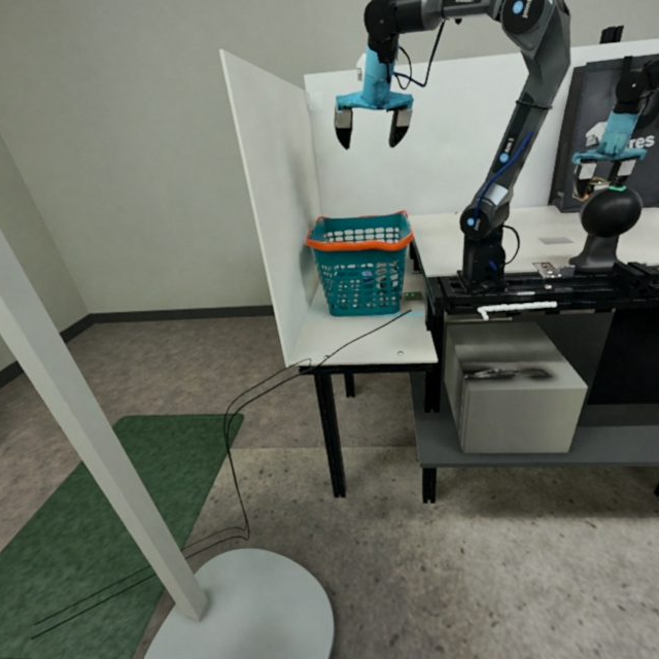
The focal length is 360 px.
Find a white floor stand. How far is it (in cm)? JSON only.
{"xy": [276, 614], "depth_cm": 89.1}
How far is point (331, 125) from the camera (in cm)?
116.7
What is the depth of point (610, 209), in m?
0.645
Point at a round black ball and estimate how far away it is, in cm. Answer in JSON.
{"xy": [604, 212], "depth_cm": 65.1}
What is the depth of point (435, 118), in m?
1.143
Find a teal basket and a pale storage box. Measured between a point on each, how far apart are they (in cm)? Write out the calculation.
Teal basket: pixel (389, 253), depth ≈ 84.4 cm
Pale storage box: pixel (533, 411), depth ≈ 77.2 cm
Difference in the image plane ≈ 46.9 cm
Depth difference = 84.4 - 77.2 = 7.2 cm
Straight-line distance = sqrt(difference in the image plane^2 + depth difference^2) = sqrt(46.9^2 + 7.2^2) = 47.4 cm
